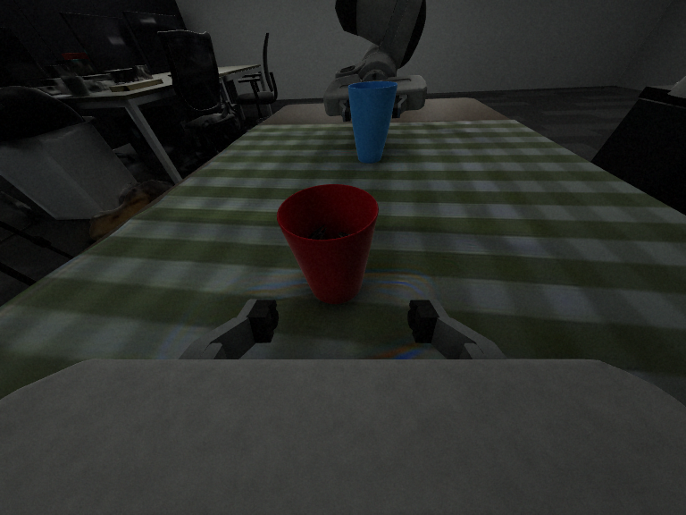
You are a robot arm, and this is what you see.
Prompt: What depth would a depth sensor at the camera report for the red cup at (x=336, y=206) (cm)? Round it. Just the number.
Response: 17

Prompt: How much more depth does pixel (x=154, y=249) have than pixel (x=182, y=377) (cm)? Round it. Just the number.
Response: 18

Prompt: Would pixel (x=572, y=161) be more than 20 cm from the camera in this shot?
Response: Yes

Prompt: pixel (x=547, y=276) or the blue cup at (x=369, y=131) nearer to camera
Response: pixel (x=547, y=276)

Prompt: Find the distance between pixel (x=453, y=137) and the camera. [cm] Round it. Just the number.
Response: 47

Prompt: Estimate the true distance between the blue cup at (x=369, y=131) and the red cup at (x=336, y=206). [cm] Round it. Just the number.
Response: 24

